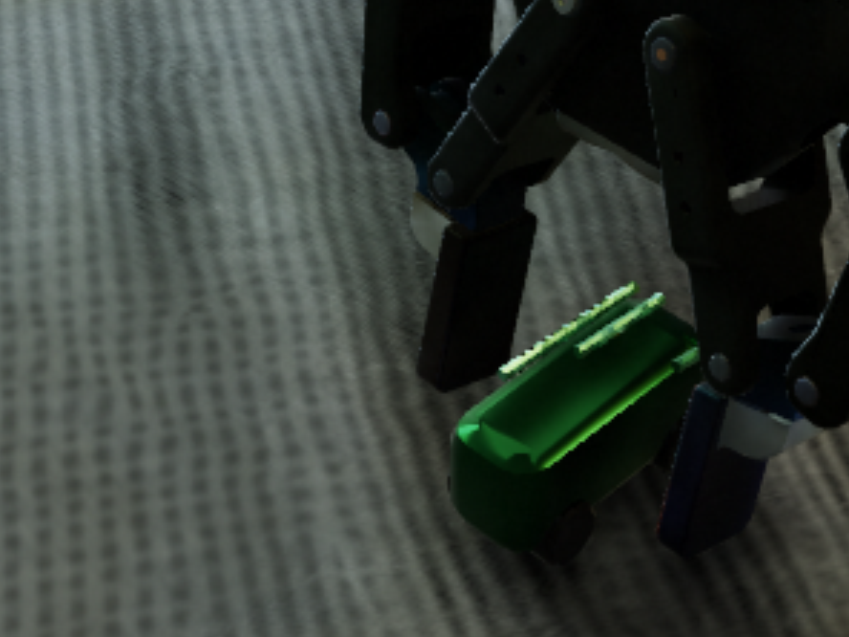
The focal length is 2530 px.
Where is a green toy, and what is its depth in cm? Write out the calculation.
Pixel: (546, 463)
Edge pixels: (518, 356), (628, 480)
Size in pixels = √((628 - 518)² + (480 - 356)²) = 166 px
True size ≈ 3.3 cm
Distance from the camera = focal length × true size / size in pixels = 2530 × 3.3 / 166 = 50.3 cm
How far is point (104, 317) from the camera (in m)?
0.543
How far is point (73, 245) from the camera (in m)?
0.559
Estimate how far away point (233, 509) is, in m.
0.505
